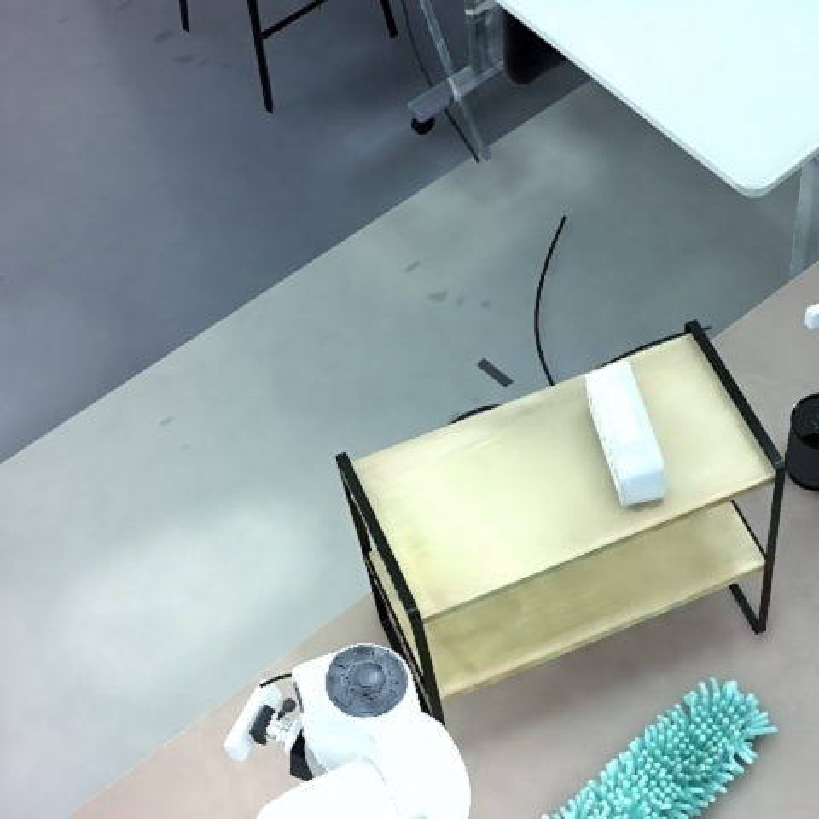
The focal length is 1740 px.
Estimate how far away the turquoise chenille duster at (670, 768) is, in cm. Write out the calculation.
Physical size ≈ 10.5 cm
Opposite edges: (642, 738), (705, 807)
Apparent size = √((705 - 642)² + (807 - 738)²) = 93 px
Depth = focal length · physical size / apparent size = 1740 · 10.5 / 93 = 196.5 cm
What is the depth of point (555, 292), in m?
3.412
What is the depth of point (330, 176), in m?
3.610
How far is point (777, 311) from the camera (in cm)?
228.5
